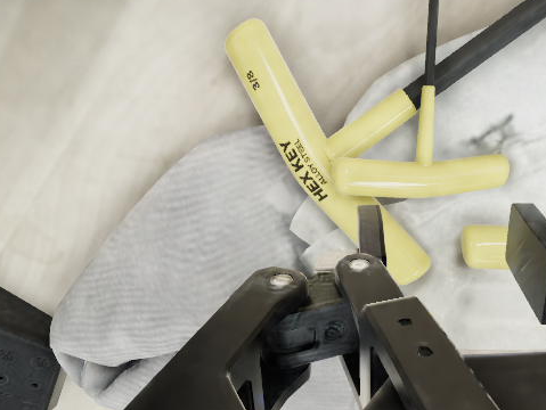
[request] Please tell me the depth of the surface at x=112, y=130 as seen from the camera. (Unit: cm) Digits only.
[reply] 25.4
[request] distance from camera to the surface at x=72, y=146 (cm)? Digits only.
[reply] 25.9
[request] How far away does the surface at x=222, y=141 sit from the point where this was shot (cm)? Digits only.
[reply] 23.7
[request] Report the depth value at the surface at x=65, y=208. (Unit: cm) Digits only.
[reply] 27.2
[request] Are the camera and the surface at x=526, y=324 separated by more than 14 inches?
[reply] no
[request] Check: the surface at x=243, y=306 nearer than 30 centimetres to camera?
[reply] yes
